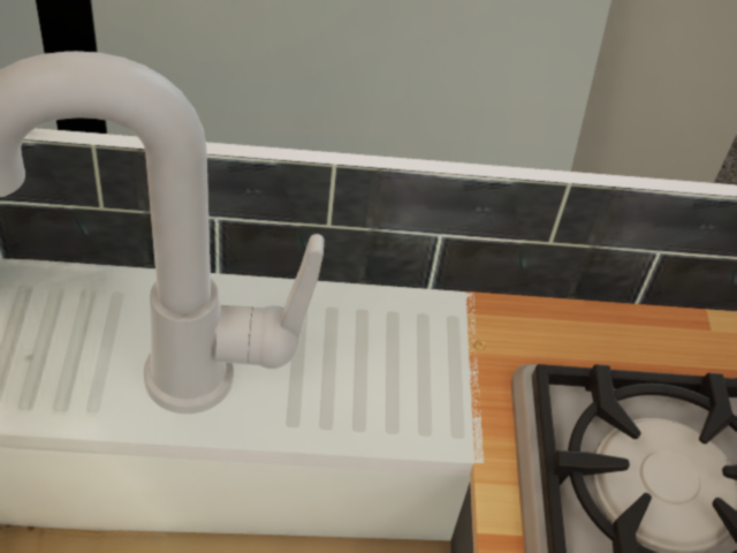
what is distance of pixel column 732, row 411 to the camera

608 mm

What's the spatial distance between pixel column 699, row 171 and pixel column 592, row 551?

961 mm

Need depth of the tap lever at column 272, row 324 from the camera.

560 mm

distance from camera to the tap spout at column 60, row 97?

426 mm

How far is pixel column 508, row 333 from where the picture was taken?

645 mm

Can you tell how far pixel column 510, row 444 is from the camera?

594 mm

Please identify which of pixel column 699, row 171 and pixel column 592, row 551 is nearest the camera.

pixel column 592, row 551

